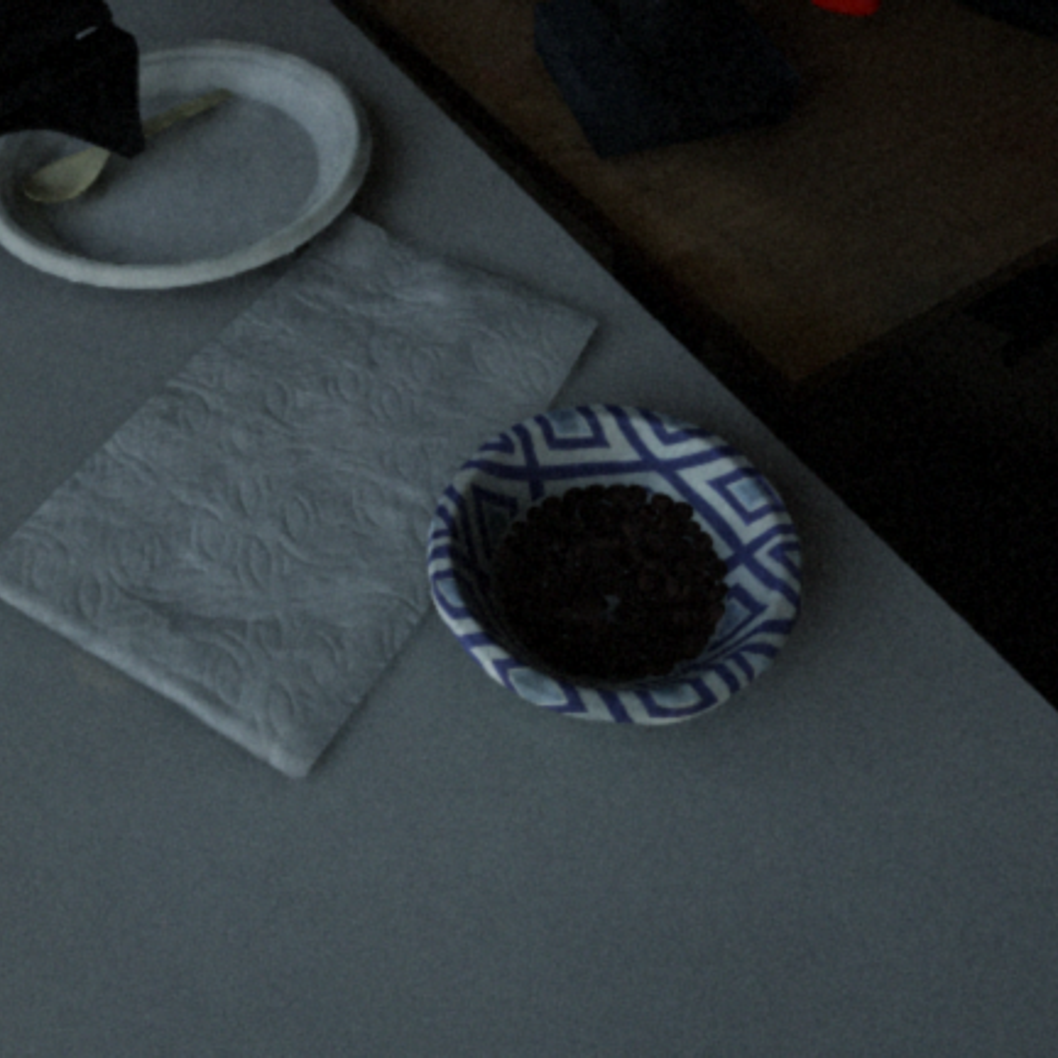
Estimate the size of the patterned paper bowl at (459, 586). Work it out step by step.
Real size ≈ 14.9 cm
Opposite edges: (429, 543), (805, 584)
Size in pixels = √((805 - 429)² + (584 - 543)²) = 378 px
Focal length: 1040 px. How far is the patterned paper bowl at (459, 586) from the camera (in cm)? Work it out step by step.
Distance from the camera = focal length × real size / size in pixels = 1040 × 14.9 / 378 = 41.0 cm
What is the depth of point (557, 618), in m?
0.43
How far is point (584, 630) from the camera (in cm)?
43.0
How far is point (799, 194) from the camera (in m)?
0.68
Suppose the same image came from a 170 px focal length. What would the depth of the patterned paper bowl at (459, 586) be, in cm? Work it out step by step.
Distance from the camera = focal length × real size / size in pixels = 170 × 14.9 / 378 = 6.7 cm
